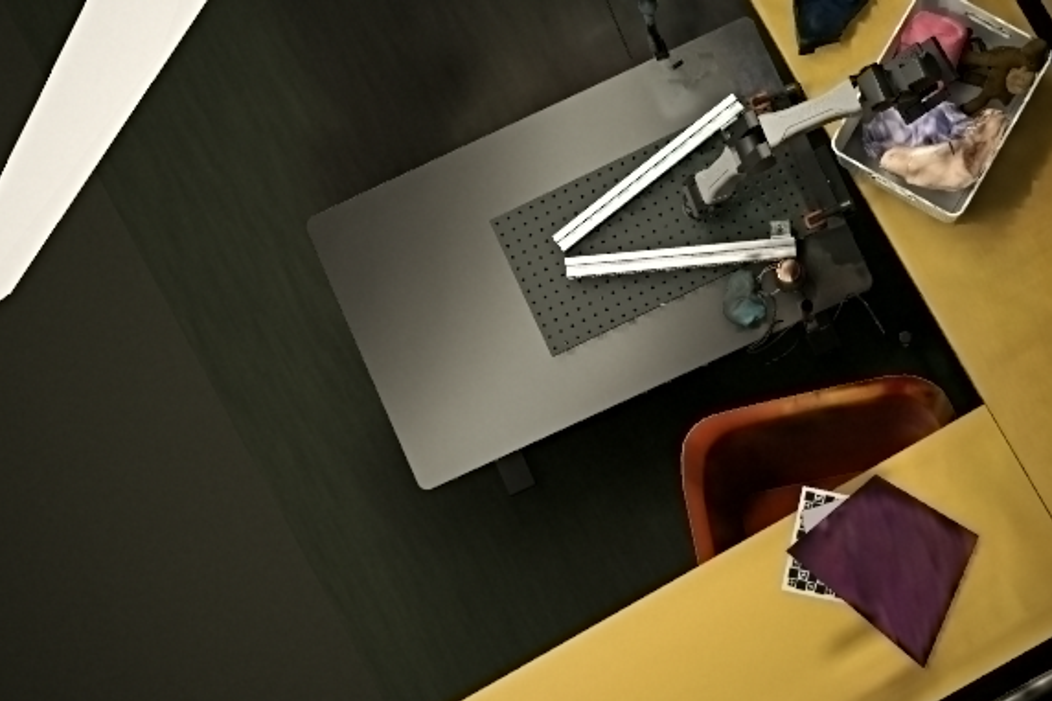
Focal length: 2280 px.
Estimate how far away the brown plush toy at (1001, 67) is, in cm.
452.3
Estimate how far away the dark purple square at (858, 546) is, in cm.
446.8
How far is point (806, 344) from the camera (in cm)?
530.3
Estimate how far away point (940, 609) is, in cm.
448.6
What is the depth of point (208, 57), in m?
5.458
